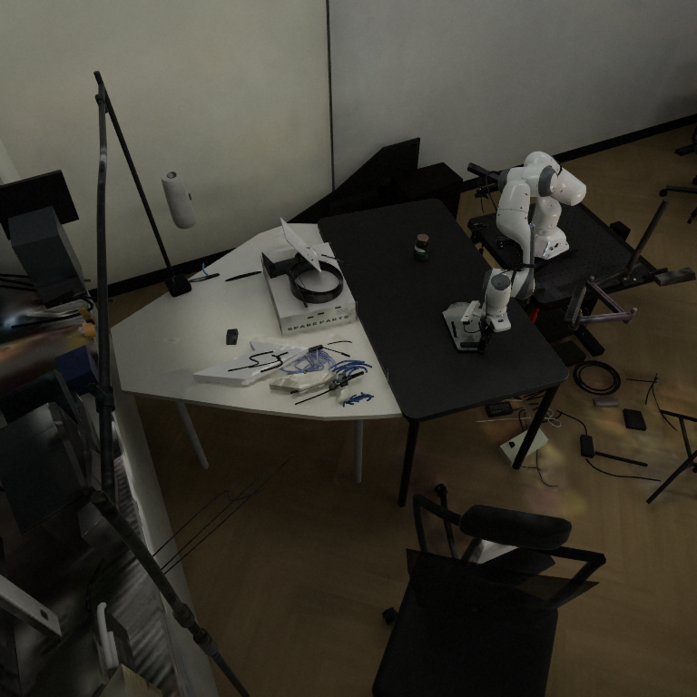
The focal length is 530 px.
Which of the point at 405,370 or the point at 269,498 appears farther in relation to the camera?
the point at 269,498

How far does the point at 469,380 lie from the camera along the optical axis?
204.1cm

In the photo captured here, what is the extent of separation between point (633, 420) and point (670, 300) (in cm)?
109.2

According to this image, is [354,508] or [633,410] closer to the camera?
[354,508]

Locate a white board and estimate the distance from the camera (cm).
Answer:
[314,260], 223.6 cm

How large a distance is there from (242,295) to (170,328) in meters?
0.35

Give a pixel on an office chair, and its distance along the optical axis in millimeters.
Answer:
[496,655], 1630 millimeters

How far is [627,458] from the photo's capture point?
2.64 meters

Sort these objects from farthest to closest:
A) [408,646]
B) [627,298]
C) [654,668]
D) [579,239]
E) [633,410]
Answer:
[627,298] → [633,410] → [579,239] → [654,668] → [408,646]

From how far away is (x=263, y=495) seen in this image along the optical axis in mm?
2519

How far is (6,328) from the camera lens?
219.6 cm

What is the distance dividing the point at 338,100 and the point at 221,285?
1.53 m

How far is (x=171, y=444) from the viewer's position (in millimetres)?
2708

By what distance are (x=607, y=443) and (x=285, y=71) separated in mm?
2633

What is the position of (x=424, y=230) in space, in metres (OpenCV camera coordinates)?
(0.380, -0.589, 2.674)

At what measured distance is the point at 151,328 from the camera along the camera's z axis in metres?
2.26

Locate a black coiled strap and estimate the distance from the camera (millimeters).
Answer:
(309, 295), 2168 millimeters

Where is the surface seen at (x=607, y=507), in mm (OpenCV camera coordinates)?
(1202, 739, 2474)

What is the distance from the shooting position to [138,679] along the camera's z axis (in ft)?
3.88

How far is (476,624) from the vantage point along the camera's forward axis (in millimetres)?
1688
